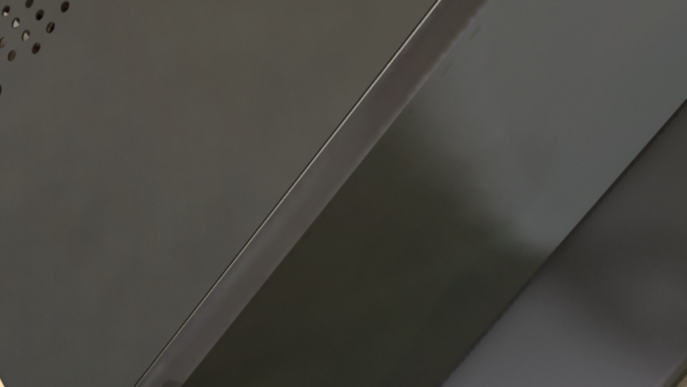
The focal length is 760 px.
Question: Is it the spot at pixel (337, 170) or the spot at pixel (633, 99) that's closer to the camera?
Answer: The spot at pixel (337, 170).

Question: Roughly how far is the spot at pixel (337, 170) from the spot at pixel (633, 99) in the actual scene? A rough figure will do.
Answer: 5 inches.

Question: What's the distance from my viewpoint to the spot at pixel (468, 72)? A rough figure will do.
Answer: 7 inches.

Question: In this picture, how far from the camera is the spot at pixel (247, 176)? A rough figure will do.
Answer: 7 inches.

